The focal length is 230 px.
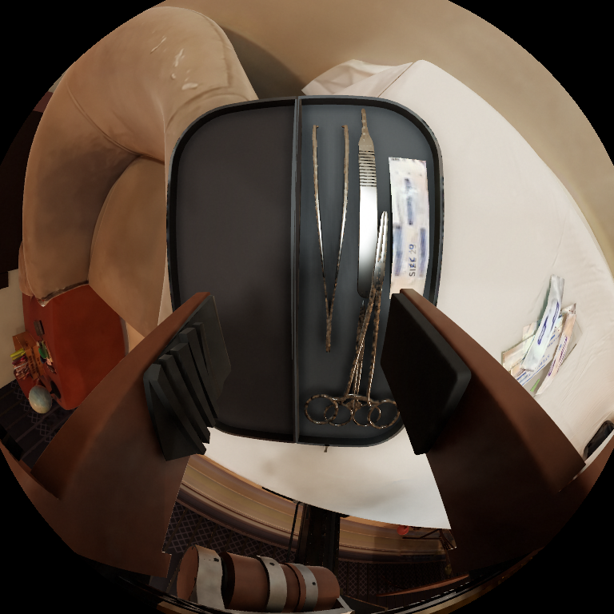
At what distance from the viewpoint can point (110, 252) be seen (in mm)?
512

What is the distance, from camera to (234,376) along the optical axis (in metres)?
0.174

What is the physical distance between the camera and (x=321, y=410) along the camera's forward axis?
17.6 centimetres

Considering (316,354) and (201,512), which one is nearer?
(316,354)

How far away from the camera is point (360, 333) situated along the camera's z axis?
5.96 inches

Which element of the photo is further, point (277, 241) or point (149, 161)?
point (149, 161)

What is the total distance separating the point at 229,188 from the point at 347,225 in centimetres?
8.2

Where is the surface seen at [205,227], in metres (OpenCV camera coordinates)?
(-0.071, -0.055, 0.144)

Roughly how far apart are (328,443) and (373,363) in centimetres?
8.7

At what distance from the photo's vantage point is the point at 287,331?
160mm

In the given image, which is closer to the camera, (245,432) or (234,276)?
(234,276)

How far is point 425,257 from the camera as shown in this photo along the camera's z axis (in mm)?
130

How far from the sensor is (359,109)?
11.3 cm

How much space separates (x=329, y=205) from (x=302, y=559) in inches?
37.45

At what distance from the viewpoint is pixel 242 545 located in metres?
0.893

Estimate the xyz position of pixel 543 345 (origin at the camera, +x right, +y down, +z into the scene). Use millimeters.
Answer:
(216, 36, 132)

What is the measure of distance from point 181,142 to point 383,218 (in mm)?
152

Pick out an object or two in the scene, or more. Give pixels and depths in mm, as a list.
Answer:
- steel tweezers [340, 247]: 131 mm
- long flat packet [538, 343]: 133 mm
- long steel clamp [383, 233]: 130 mm
- scalpel handle [367, 149]: 119 mm
